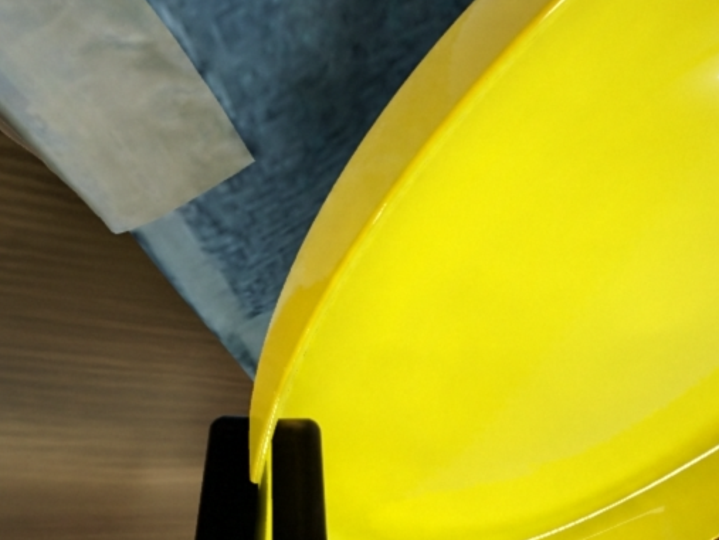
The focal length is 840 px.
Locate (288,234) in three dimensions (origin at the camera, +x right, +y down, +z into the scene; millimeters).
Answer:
(-13, -6, 152)

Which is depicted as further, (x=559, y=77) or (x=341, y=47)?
(x=341, y=47)

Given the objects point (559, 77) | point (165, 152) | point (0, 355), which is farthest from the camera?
point (0, 355)

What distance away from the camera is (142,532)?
0.23 meters

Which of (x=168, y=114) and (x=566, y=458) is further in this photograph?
(x=566, y=458)

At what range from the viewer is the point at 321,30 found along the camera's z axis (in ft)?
0.43

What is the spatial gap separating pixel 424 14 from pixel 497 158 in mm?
37

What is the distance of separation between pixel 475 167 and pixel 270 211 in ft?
0.15

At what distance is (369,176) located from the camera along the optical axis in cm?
8.9

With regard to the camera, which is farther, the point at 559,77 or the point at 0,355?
the point at 0,355

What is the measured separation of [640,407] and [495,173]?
0.09 meters

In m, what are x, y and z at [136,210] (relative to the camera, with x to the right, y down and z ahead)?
(-0.037, -0.010, 0.139)

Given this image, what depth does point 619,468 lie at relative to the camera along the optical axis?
20.6 centimetres

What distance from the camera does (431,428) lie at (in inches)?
5.90

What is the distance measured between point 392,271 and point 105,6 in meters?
0.05

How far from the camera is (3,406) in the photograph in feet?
0.58

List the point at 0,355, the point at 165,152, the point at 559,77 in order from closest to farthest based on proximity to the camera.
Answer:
the point at 559,77 < the point at 165,152 < the point at 0,355

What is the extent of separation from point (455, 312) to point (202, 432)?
107 millimetres

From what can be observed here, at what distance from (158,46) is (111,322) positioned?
0.248 feet

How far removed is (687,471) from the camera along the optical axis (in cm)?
21.9

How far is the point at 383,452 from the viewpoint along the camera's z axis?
0.489 feet

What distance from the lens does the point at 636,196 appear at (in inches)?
5.21

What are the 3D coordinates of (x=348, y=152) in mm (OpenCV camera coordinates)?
(-2, -20, 146)
